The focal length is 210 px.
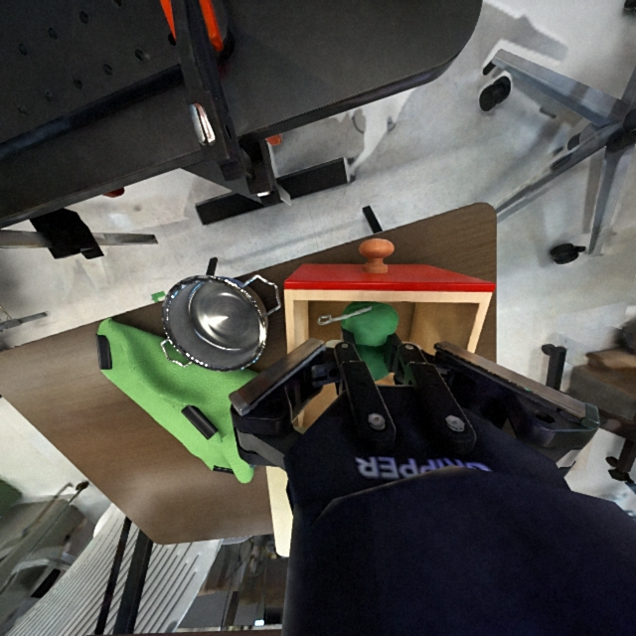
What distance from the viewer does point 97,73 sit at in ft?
0.469

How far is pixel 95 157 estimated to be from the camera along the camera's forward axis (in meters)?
0.172

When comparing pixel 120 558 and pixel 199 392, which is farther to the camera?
pixel 120 558

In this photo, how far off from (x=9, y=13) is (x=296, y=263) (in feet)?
0.779

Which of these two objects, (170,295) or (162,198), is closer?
(170,295)

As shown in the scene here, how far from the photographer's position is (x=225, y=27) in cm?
13.2

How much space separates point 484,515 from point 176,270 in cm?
114.9

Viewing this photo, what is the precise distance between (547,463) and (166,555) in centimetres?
95.0

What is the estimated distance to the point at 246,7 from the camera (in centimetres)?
13.6

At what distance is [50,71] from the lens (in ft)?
0.473

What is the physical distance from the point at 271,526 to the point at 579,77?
4.809 ft

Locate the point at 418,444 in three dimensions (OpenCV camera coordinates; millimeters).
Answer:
(32, 41, 68)

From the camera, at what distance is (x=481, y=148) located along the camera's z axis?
730 millimetres

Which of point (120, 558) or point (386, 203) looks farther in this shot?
point (386, 203)

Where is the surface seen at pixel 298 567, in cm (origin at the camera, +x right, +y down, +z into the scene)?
(-0.4, 4.8, 4.1)

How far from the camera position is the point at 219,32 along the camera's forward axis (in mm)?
130

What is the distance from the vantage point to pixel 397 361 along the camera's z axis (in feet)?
0.418

